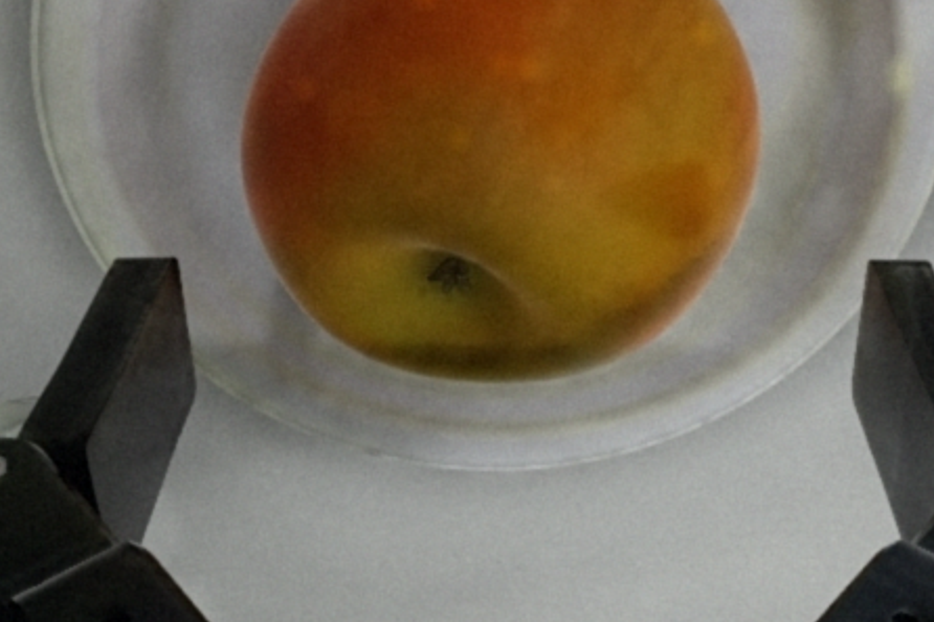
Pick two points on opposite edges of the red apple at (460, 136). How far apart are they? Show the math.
Real size ~ 7.2 cm
Endpoints: (240, 136), (759, 136)
Size in pixels = 759 - 240 = 519 px
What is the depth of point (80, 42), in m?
0.21
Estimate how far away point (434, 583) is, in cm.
29.3
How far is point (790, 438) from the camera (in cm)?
27.4
